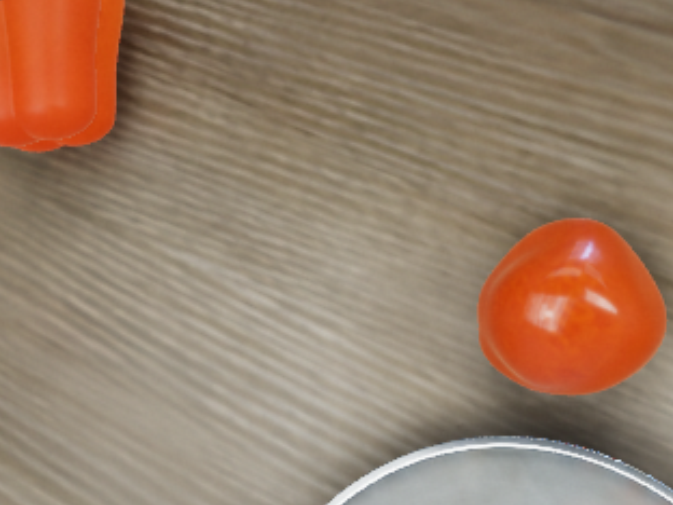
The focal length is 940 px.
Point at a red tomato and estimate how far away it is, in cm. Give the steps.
Position in the image: (536, 320)
Endpoints: (496, 368), (640, 260)
Span in the image = sqrt((640 - 496)^2 + (368 - 260)^2) = 180 px
Real span: about 4.4 cm
Depth = focal length * real span / span in the image = 940 * 4.4 / 180 = 23.0 cm
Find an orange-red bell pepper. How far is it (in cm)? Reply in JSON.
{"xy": [29, 85], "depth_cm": 26.5}
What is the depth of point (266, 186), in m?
0.280
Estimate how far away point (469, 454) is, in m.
0.224
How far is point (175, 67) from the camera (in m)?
0.298
